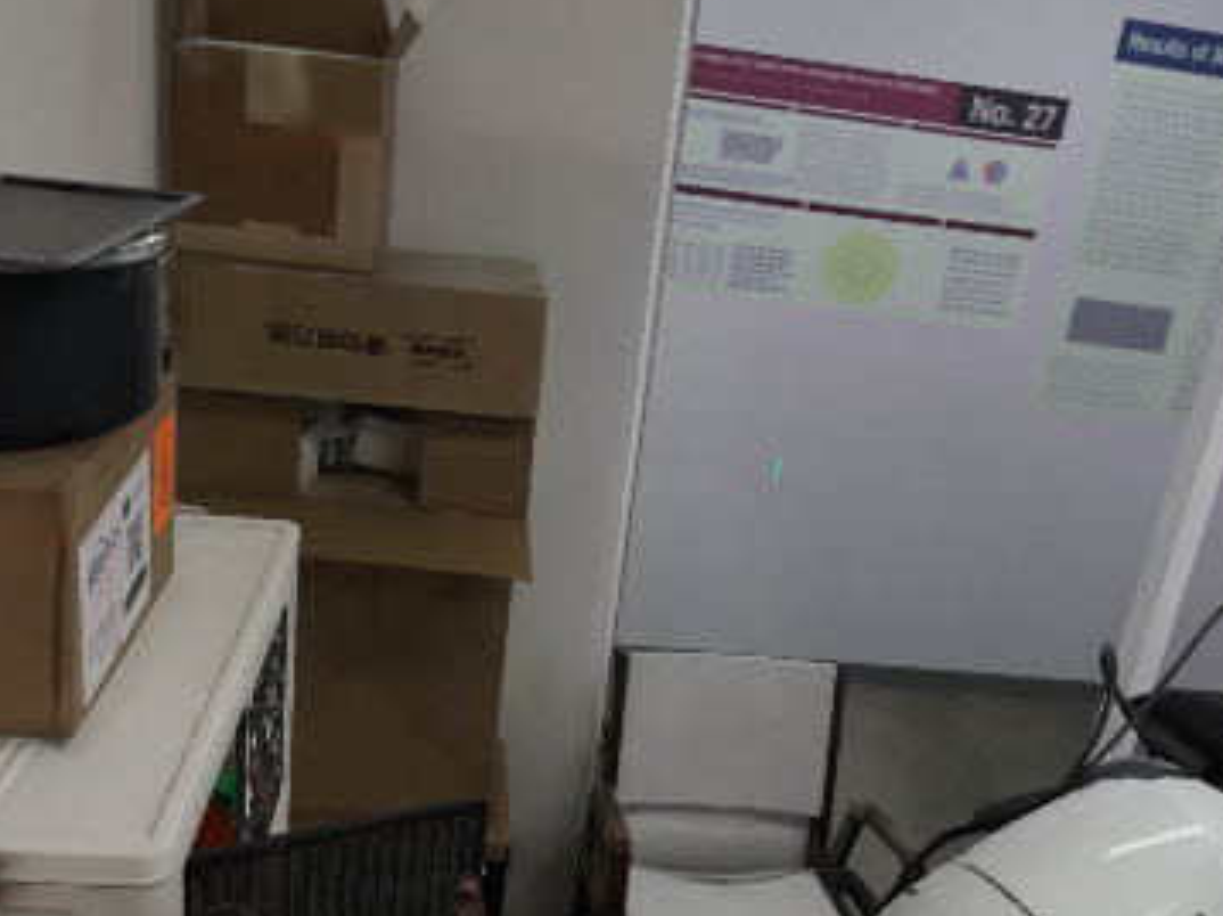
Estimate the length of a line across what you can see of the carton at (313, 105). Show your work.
Actual size ≈ 29.8 cm
Edge pixels: (171, 92), (396, 113)
Apparent size = sqrt((396 - 171)^2 + (113 - 92)^2) = 226 px
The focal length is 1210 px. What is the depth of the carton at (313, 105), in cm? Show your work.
Depth = focal length * actual size / apparent size = 1210 * 29.8 / 226 = 159.5 cm
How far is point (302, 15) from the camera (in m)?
1.75
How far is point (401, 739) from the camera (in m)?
1.98
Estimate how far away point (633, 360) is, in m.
2.08
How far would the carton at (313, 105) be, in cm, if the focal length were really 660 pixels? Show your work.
Depth = focal length * actual size / apparent size = 660 * 29.8 / 226 = 87.0 cm
